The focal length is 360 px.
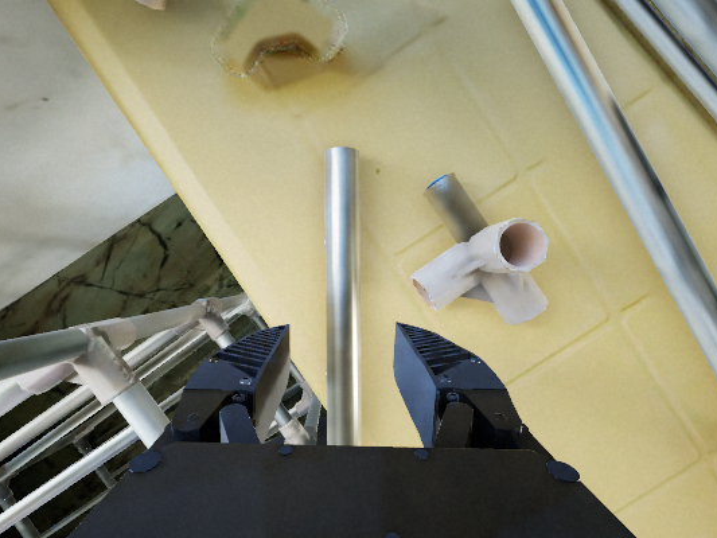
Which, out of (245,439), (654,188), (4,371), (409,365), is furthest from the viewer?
(654,188)

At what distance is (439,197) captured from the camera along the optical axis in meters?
0.216

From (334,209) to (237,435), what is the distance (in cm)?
14.8

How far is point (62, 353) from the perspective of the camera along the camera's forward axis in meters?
0.216

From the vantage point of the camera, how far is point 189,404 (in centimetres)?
10.1

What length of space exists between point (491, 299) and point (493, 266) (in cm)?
3.8

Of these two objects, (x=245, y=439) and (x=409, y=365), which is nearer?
(x=245, y=439)

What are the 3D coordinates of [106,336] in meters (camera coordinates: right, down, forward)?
(-0.184, 0.050, 0.255)

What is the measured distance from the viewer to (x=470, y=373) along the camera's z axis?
0.409 feet

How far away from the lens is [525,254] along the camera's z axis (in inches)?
7.76

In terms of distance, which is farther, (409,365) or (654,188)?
(654,188)

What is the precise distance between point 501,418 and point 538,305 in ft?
0.436

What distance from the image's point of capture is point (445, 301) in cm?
21.6

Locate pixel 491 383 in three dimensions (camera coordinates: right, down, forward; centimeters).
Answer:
(4.2, 3.6, 11.8)

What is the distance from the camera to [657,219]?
22.4 centimetres

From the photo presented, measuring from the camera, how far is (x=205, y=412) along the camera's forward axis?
0.098m

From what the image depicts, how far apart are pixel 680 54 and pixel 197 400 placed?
32.2 centimetres
